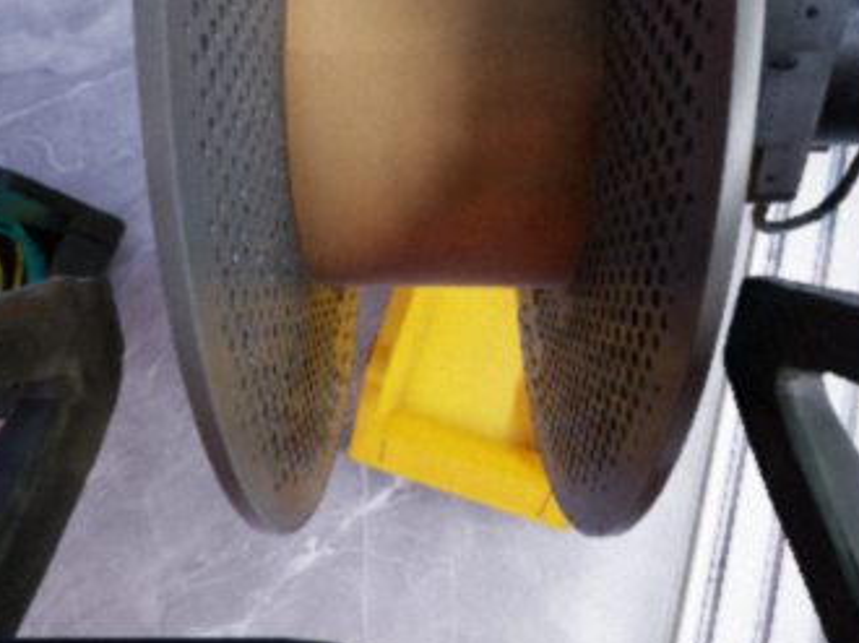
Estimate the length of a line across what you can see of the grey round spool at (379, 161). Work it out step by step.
True size ≈ 6.6 cm
Endpoints: (146, 161), (751, 161)
Size in the image = 751 - 146 = 605 px
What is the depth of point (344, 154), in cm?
12.7
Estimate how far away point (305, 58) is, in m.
0.12
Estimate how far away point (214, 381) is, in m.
0.09
